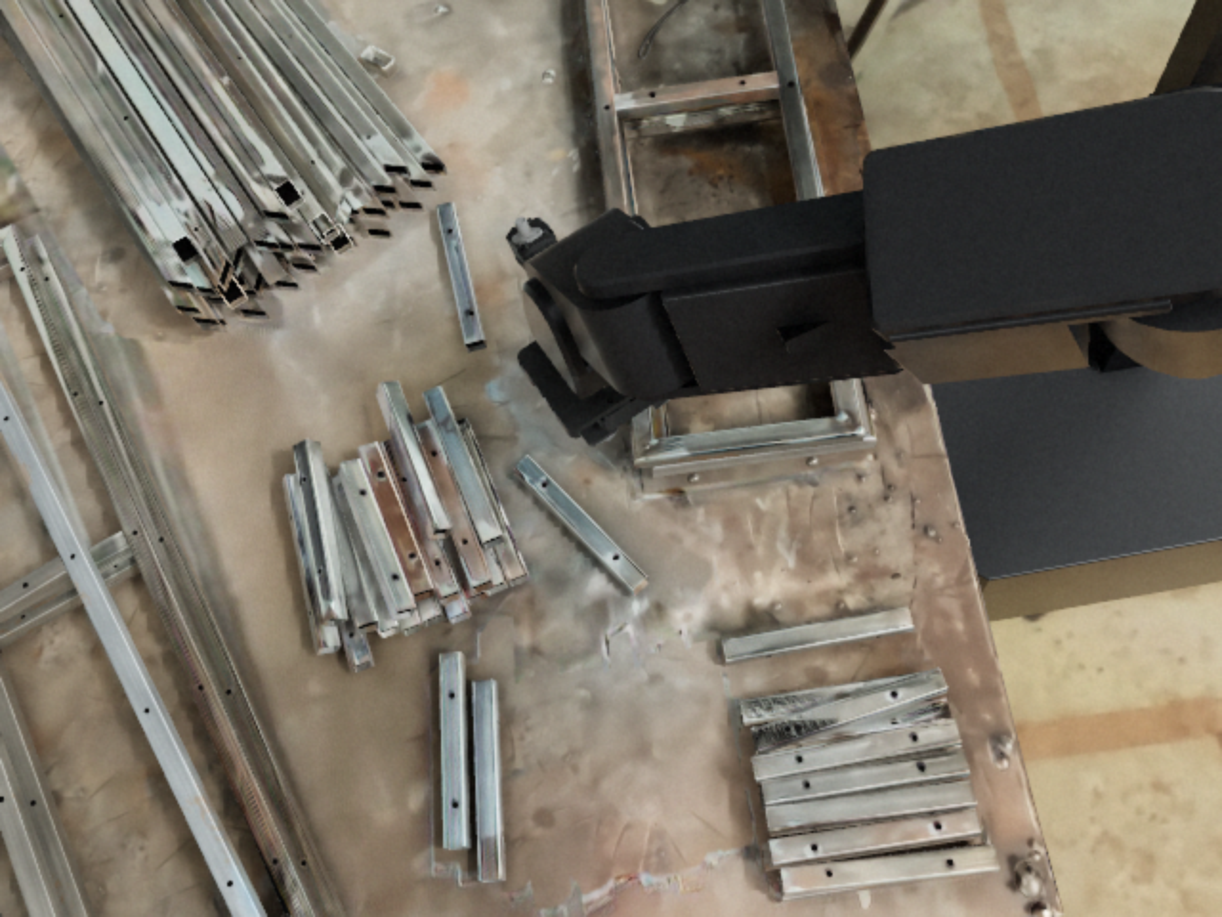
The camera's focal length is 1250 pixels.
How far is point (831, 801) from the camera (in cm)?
76.6
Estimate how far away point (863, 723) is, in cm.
79.8
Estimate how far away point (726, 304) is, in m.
0.58
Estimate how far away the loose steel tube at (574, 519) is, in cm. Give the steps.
Actual span ~ 12.9 cm
Endpoints: (517, 462), (643, 588)
Apparent span = sqrt((643 - 517)**2 + (588 - 462)**2) = 178 px
Depth = focal length * actual span / apparent span = 1250 * 12.9 / 178 = 90.6 cm
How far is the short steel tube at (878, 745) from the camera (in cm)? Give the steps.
Actual span ~ 12.9 cm
Endpoints: (753, 769), (958, 731)
Apparent span = sqrt((958 - 753)**2 + (769 - 731)**2) = 208 px
Depth = focal length * actual span / apparent span = 1250 * 12.9 / 208 = 77.5 cm
